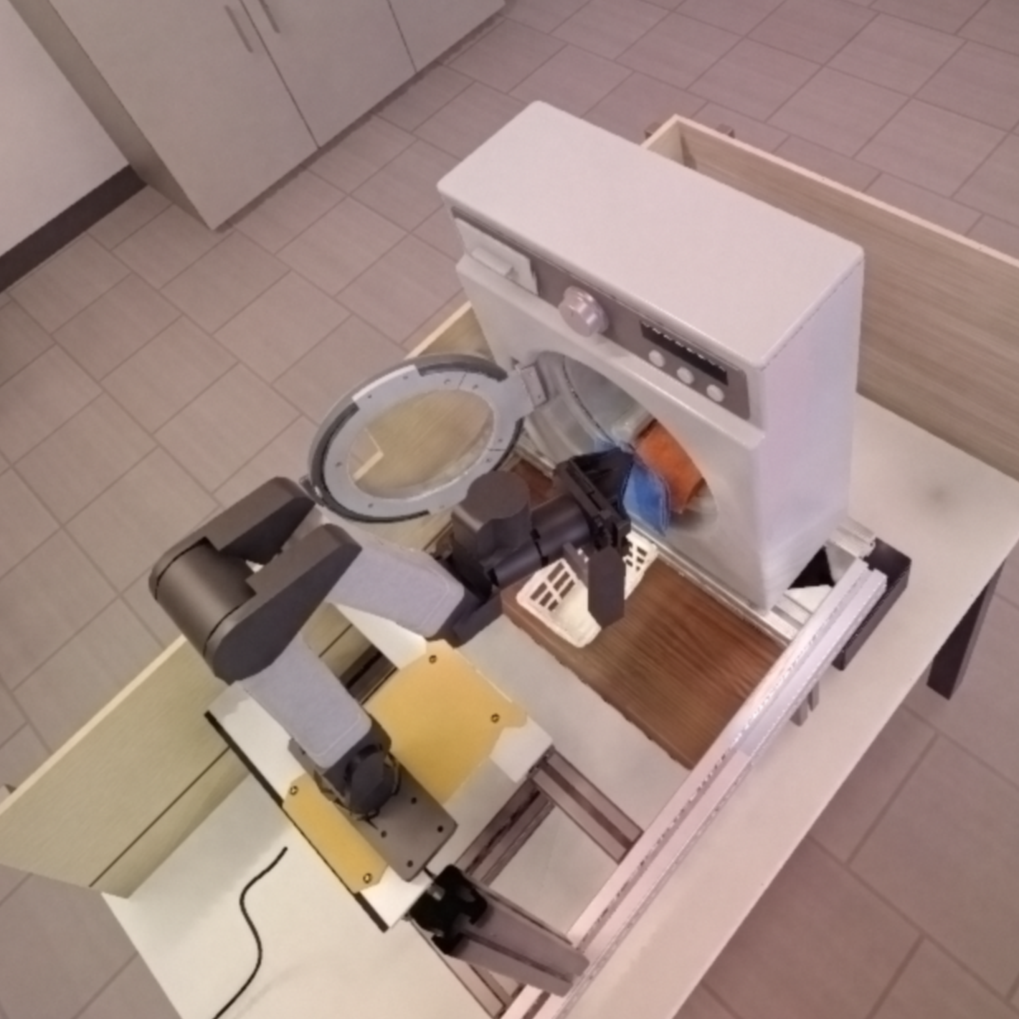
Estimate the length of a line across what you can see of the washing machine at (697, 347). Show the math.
Real size ≈ 48.1 cm
Endpoints: (449, 171), (851, 457)
Size in pixels = √((851 - 449)² + (457 - 171)²) = 493 px
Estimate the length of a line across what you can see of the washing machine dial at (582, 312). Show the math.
Real size ≈ 4.8 cm
Endpoints: (563, 293), (601, 331)
Size in pixels = √((601 - 563)² + (331 - 293)²) = 54 px
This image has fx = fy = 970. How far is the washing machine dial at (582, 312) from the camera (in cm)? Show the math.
Distance from the camera = focal length × real size / size in pixels = 970 × 4.8 / 54 = 86.2 cm
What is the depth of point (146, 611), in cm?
229.1
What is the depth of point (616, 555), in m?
0.889
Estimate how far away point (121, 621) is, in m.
2.287
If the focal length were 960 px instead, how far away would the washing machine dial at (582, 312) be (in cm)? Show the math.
Distance from the camera = focal length × real size / size in pixels = 960 × 4.8 / 54 = 85.3 cm
